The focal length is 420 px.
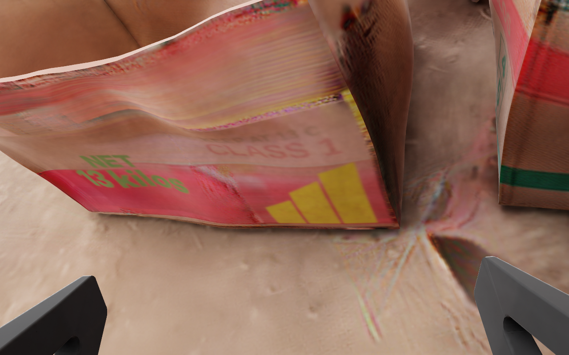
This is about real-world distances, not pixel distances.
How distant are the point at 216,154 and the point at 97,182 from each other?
0.668 ft

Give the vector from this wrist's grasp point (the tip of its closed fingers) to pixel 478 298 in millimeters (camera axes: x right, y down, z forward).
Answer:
(50, 4, -1)

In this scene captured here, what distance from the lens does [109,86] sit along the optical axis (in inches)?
11.77

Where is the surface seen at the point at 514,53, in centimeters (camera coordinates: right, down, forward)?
(14.7, -7.9, 26.7)

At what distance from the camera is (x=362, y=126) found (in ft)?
0.961

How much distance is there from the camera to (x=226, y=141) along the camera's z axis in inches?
13.27

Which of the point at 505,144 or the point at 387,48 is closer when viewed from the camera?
the point at 387,48

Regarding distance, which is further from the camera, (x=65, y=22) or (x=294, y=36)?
(x=65, y=22)

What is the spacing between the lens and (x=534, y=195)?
354mm

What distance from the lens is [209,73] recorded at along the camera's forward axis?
268 mm

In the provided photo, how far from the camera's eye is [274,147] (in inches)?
12.92

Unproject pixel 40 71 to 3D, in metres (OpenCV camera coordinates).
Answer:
(-0.174, -0.076, 0.298)

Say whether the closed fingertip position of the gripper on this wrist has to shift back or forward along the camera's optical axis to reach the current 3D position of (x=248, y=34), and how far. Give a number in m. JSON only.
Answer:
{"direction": "forward", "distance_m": 0.136}

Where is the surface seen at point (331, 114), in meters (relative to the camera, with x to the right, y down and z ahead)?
(0.032, -0.043, 0.285)

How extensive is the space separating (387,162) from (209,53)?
0.166 metres

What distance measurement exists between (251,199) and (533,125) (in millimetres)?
242

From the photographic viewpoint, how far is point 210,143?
35.5 cm

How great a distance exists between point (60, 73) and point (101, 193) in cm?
26.1

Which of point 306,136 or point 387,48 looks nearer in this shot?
point 387,48

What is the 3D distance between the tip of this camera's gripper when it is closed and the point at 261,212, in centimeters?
31.6

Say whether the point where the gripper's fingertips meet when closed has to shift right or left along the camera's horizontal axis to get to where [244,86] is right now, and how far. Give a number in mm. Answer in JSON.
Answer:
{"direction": "left", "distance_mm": 28}

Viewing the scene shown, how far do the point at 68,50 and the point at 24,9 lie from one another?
72 mm

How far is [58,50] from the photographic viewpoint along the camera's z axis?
0.556 meters

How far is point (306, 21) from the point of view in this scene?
23.4 centimetres

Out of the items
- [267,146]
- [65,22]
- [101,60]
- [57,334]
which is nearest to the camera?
[57,334]

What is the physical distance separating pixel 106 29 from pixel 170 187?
1.070 ft

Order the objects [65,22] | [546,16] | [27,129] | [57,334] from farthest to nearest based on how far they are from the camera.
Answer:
[65,22], [27,129], [546,16], [57,334]
